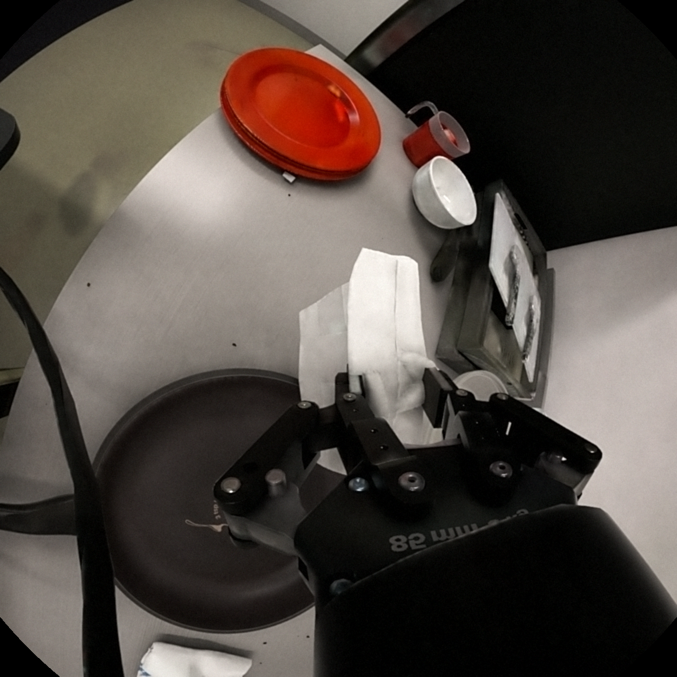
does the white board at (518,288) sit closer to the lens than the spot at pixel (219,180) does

no

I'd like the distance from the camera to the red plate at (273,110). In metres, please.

It's 0.324 metres away.

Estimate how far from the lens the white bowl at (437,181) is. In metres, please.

Somewhere near 0.497 metres.

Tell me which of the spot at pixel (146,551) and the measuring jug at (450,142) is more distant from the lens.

The measuring jug at (450,142), by depth.

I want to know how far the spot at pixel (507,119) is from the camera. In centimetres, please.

Roughly 45.2 centimetres from the viewpoint.

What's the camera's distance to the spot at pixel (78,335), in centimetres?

It's 21.5 centimetres away.

